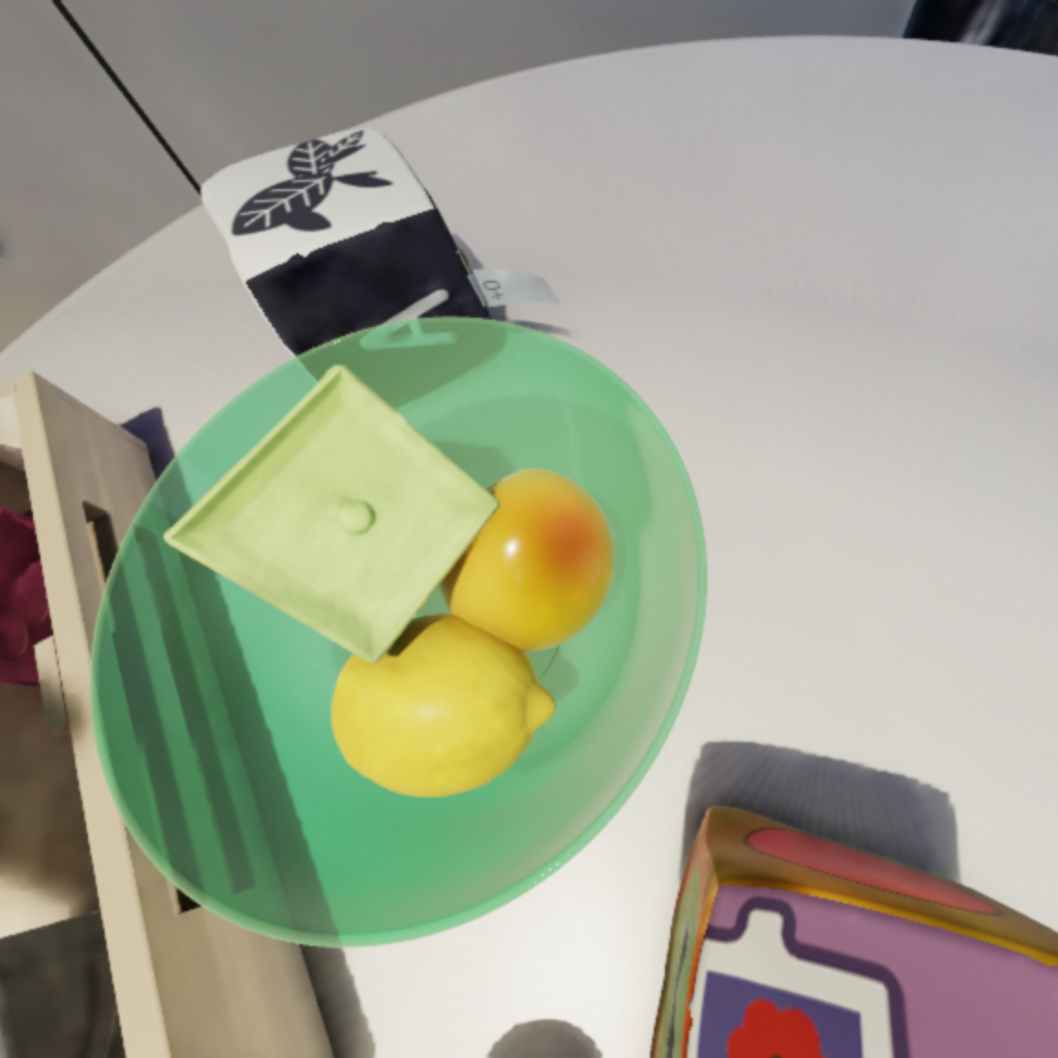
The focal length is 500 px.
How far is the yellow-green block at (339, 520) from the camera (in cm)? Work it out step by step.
Physical span ≈ 5.3 cm
Opposite edges: (268, 602), (418, 431)
Span in the image = √((418 − 268)² + (602 − 431)²) = 227 px
Distance = focal length × physical span ÷ span in the image = 500 × 5.3 ÷ 227 = 11.7 cm
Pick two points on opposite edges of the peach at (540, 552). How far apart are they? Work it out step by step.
Physical span ≈ 5.4 cm
Opposite edges: (500, 638), (574, 481)
Span in the image = √((574 − 500)² + (638 − 481)²) = 174 px
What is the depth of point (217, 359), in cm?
26.6
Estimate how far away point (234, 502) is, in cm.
11.1
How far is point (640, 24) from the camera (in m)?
0.608
